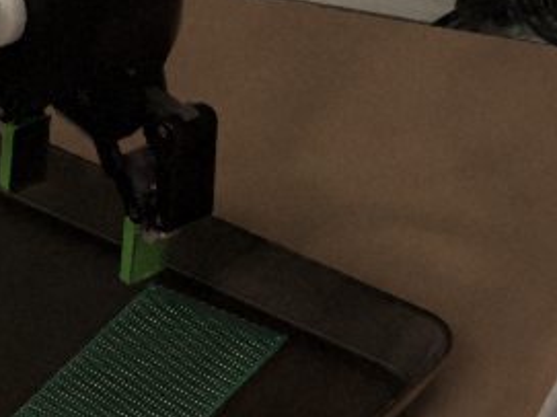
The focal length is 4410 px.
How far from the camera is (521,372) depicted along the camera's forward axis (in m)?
2.100

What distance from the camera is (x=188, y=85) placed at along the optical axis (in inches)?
90.04

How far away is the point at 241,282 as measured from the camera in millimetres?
2145

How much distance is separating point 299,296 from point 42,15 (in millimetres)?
242

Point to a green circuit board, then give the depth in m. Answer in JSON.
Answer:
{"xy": [167, 397], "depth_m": 2.089}

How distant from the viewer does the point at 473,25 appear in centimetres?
253.0

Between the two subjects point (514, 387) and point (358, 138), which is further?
point (358, 138)

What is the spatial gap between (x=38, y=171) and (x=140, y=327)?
91 millimetres

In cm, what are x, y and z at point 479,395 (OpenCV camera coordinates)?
(9.5, 8.8, 208.9)

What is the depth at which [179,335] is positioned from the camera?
6.967 feet

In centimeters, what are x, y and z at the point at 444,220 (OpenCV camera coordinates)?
(8.3, 0.6, 219.1)

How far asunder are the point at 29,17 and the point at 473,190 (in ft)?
1.082

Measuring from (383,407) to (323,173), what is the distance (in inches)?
7.29

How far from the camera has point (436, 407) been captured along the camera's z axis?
2.083 meters

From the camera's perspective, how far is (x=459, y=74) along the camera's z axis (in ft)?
7.492

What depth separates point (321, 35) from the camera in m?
2.315
